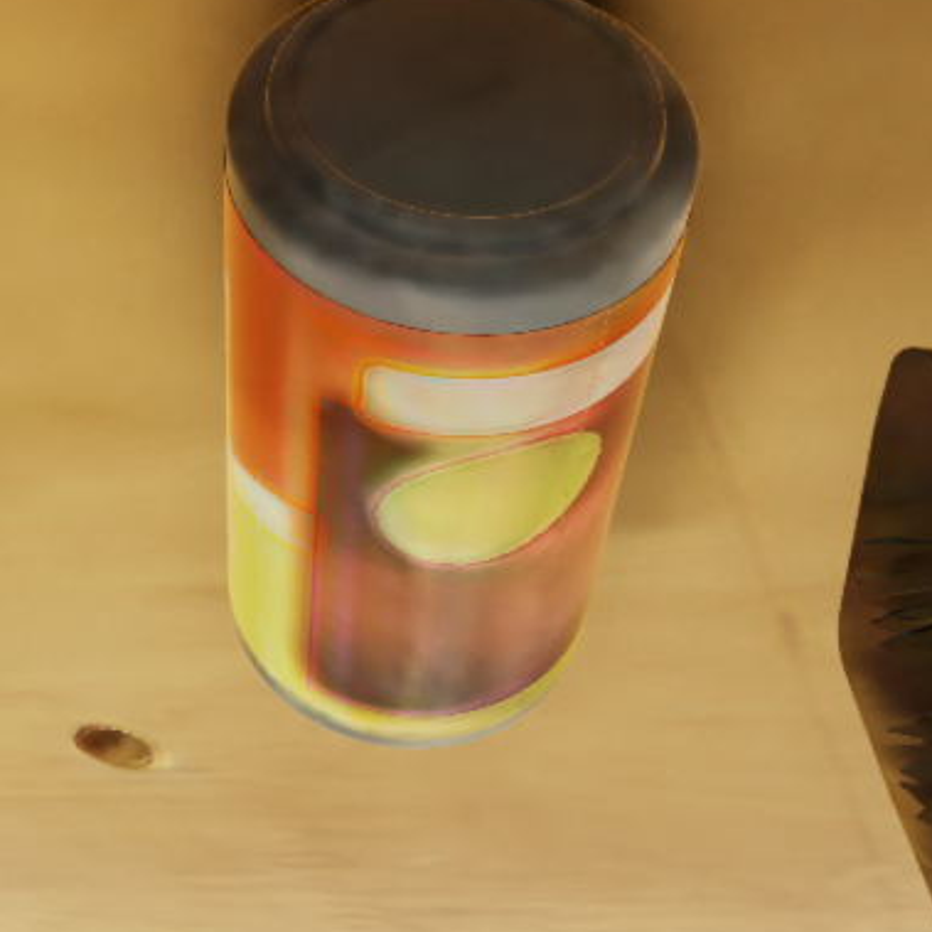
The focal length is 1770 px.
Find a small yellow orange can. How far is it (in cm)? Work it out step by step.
Position in the image: (402, 367)
Edge pixels: (226, 360), (651, 360)
Span in the image = 651 - 226 = 425 px
Physical span ~ 2.7 cm
Distance = focal length * physical span / span in the image = 1770 * 2.7 / 425 = 11.2 cm
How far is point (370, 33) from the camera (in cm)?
10.8
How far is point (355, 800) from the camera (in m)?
0.202
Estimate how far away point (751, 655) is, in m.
0.165
